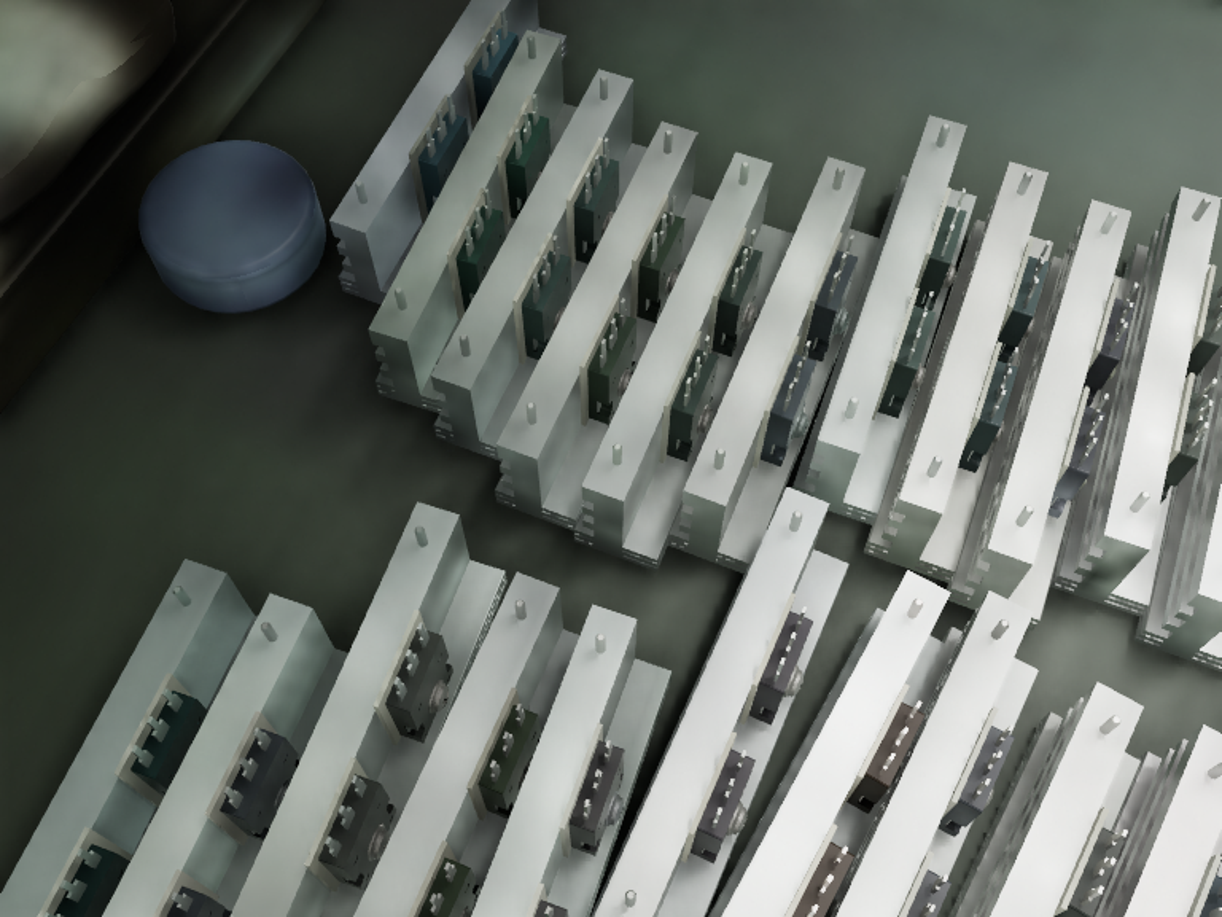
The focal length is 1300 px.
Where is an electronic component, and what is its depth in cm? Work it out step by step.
Pixel: (710, 811)
Opposite edges: (687, 699), (777, 740)
Span in the image = √((777 - 687)² + (740 - 699)²) = 99 px
Physical span ≈ 1.9 cm
Depth = focal length · physical span / span in the image = 1300 · 1.9 / 99 = 24.9 cm
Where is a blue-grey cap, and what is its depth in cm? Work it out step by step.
Pixel: (266, 206)
Opposite edges: (148, 251), (317, 201)
Span in the image = √((317 - 148)² + (251 - 201)²) = 176 px
Physical span ≈ 4.0 cm
Depth = focal length · physical span / span in the image = 1300 · 4.0 / 176 = 29.5 cm
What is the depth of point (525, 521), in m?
0.29
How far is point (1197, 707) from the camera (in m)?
0.27
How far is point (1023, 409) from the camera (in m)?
0.28
